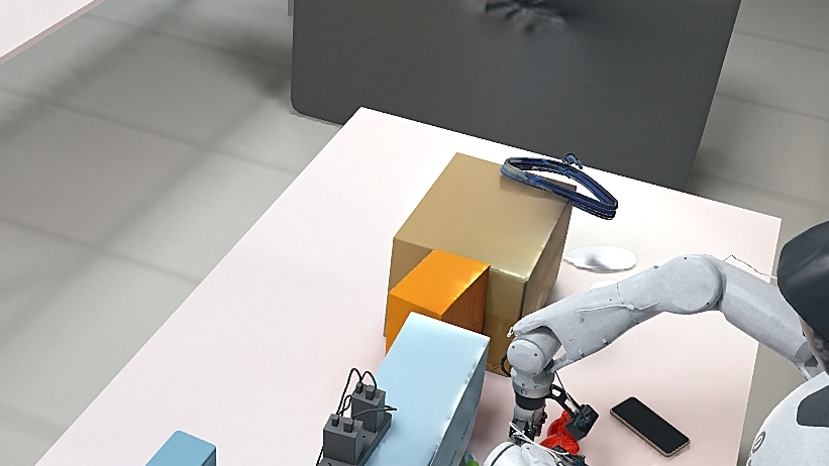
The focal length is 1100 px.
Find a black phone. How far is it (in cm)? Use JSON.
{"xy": [663, 443], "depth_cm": 223.5}
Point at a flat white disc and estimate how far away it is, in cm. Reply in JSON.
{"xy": [598, 256], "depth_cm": 274.5}
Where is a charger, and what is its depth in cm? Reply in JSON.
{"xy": [346, 436], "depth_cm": 170.4}
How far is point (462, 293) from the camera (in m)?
2.150
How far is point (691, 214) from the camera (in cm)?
295.8
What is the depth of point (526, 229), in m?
2.355
